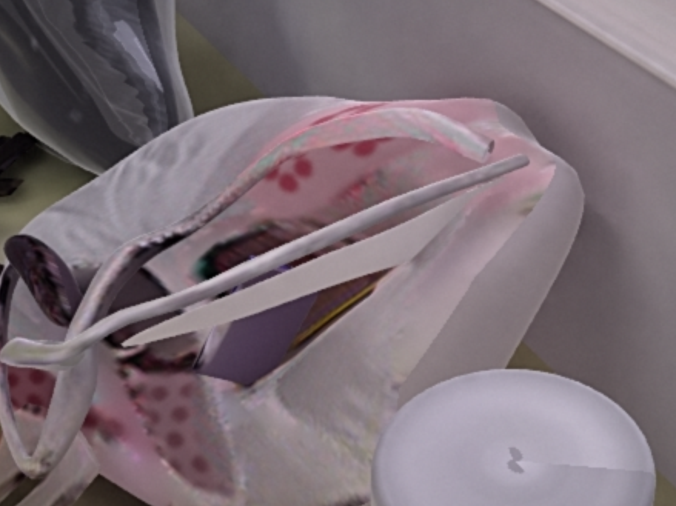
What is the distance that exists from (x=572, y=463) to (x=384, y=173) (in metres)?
0.285

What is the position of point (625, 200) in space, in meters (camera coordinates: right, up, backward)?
(0.094, 0.017, -0.396)

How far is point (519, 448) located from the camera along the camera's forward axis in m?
0.132

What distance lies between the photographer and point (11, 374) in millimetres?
438

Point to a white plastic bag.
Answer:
(237, 402)

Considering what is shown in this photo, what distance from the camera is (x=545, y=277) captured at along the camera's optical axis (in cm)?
37.4

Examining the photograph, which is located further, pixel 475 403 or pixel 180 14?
pixel 180 14

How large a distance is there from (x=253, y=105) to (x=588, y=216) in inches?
5.91

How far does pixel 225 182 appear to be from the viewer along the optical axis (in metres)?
0.440

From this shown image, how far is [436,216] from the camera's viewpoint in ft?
1.183

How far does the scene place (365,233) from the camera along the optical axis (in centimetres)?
42.0

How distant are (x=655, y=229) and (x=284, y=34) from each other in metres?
0.277

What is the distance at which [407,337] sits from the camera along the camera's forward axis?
0.358 meters

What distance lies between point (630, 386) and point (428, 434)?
0.309 meters

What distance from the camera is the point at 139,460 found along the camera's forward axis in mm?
416

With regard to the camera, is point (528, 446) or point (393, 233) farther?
point (393, 233)

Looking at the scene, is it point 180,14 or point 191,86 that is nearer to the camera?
point 191,86

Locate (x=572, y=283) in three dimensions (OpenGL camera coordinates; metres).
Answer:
(0.086, -0.011, -0.442)
